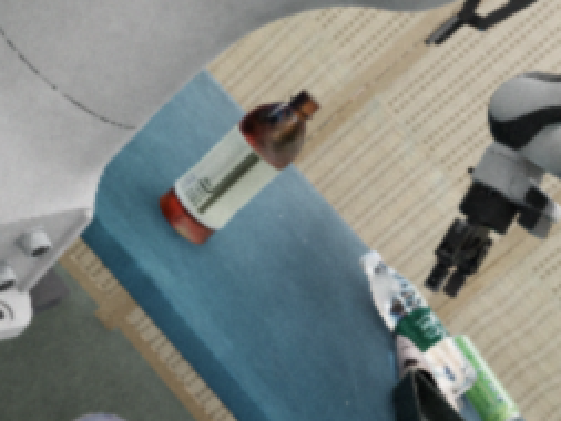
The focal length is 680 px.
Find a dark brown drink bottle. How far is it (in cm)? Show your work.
Position in the image: (269, 136)
Endpoints: (175, 229), (312, 96)
Apparent size = √((312 - 175)² + (229 - 96)²) = 191 px
Physical size ≈ 19.0 cm
Distance = focal length · physical size / apparent size = 680 · 19.0 / 191 = 67.6 cm
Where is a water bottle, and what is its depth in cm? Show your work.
Position in the image: (400, 306)
Endpoints: (370, 264), (464, 391)
Apparent size = √((464 - 370)² + (391 - 264)²) = 158 px
Physical size ≈ 21.6 cm
Distance = focal length · physical size / apparent size = 680 · 21.6 / 158 = 93.0 cm
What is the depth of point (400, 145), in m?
1.56
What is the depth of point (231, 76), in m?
1.61
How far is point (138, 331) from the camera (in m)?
1.72
